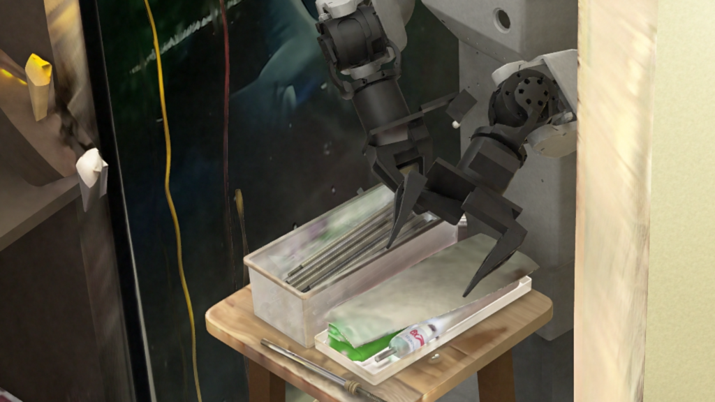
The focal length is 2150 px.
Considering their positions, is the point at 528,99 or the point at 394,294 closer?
the point at 528,99

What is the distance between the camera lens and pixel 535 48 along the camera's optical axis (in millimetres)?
2529

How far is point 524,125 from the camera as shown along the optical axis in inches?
87.22

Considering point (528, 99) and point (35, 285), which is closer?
point (528, 99)

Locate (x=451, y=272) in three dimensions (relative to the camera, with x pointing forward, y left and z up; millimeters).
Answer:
(2570, -113, -86)

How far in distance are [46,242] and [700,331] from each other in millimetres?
948

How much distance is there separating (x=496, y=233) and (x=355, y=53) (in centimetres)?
42.2

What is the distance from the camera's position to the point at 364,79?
2.48m

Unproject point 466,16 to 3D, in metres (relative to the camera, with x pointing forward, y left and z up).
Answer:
(2.572, -0.130, 0.221)

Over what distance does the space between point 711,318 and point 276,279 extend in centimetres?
52.6

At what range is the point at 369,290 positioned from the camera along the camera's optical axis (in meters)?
2.55

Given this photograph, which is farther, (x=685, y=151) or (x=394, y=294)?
(x=394, y=294)

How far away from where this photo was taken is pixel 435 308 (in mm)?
2519

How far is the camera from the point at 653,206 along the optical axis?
2168 millimetres

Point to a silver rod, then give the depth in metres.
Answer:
(294, 271), 2.600 metres

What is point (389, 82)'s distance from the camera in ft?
8.16

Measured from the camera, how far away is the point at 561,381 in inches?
114.35

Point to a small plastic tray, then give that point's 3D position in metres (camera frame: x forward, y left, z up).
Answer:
(382,371), at (2.462, -0.028, -0.196)

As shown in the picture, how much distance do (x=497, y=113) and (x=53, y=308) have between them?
0.87 meters
